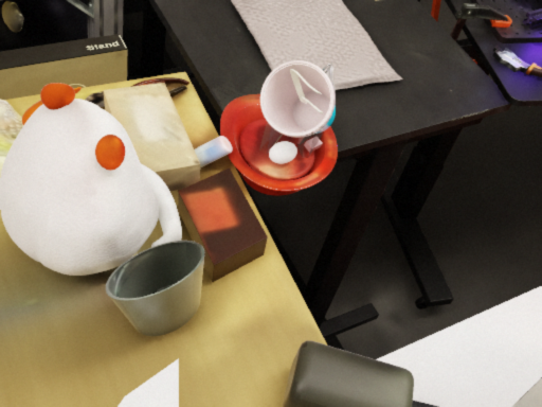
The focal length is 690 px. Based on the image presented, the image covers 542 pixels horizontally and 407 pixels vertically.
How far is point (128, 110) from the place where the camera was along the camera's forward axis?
931 millimetres

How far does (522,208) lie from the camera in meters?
2.09

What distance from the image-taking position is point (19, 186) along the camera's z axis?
697 millimetres

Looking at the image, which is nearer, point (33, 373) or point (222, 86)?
point (33, 373)

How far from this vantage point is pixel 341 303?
176.1 cm

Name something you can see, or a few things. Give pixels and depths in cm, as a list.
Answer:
- white egg (290, 151): 95.3 cm
- gray cup (161, 308): 70.5 cm
- small white cylinder (218, 143): 91.3 cm
- dark brown box (224, 215): 84.4 cm
- white plush (102, 193): 68.8 cm

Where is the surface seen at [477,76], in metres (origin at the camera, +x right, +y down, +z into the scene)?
(0.367, -0.225, 1.228)

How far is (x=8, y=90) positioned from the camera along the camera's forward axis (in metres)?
1.17

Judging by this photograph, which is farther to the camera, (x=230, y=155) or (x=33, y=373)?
(x=230, y=155)

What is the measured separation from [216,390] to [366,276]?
3.690 ft

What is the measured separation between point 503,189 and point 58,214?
1.71 meters

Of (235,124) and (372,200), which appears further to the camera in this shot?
(372,200)

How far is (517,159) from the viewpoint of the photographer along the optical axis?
7.302 ft

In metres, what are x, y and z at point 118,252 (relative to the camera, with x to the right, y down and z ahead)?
(-0.166, 0.054, 0.753)

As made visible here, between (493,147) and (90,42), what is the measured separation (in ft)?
4.81

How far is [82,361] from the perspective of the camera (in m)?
0.74

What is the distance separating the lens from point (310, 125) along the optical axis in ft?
3.21

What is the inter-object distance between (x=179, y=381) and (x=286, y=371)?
12.0 cm
